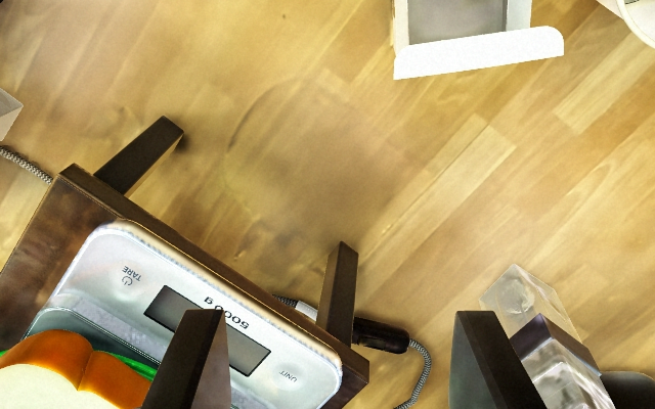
Q1. Sideways and up-down adjustment to point the claw at the point at (292, 376) in cm? A rough figure will do. Answer in a sentence.
A1. The offset is 2 centimeters to the left and 12 centimeters down.

Q2. Distance, please: fingertips to the inline cable switch located at (399, 343). Give it in cm. A rough figure will do. Tell me briefly.
A2. Roughly 37 centimeters.

Q3. The gripper tips — how far from the point at (425, 233) in cm? A rough figure will do. Answer in a sentence.
A3. It measures 34 centimeters.

Q4. The point at (618, 304) is to the right of the end effector, true?
A4. yes

Q5. Along the viewing direction, how far away is the point at (618, 304) in cm? A rough figure will do. Tell me briefly.
A5. Depth: 45 centimeters.

Q6. Along the gripper's pointing direction, how far is the fingertip plane from the point at (292, 376) in cm? A rough figure will do. Tell me briefly.
A6. 16 centimeters more.

